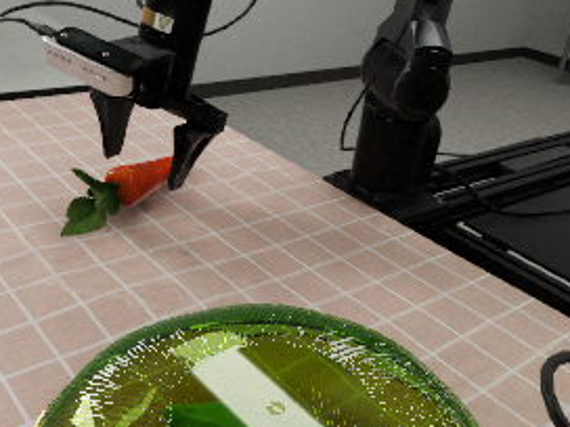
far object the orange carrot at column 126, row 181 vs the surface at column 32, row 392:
orange carrot at column 126, row 181
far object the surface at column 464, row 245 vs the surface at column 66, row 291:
surface at column 464, row 245
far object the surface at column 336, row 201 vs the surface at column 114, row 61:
surface at column 336, row 201
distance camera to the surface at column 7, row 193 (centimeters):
65
